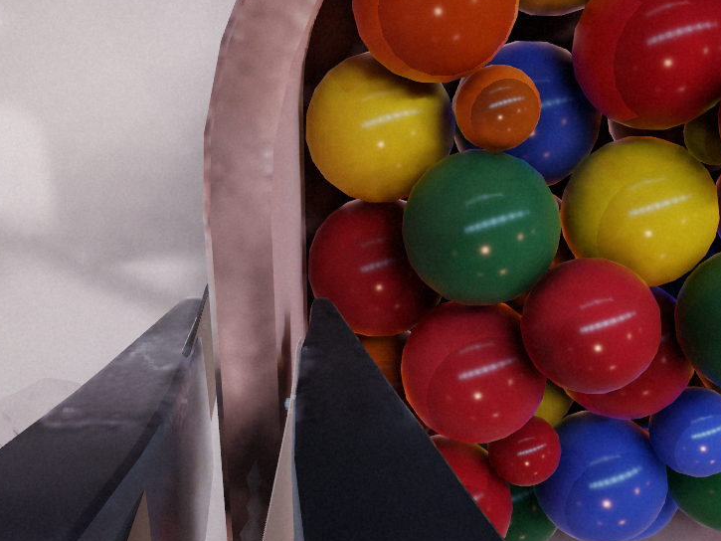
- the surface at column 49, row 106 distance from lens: 0.138 m
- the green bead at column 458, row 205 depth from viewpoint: 0.090 m
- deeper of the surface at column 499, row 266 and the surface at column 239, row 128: the surface at column 499, row 266
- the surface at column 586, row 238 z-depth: 0.097 m
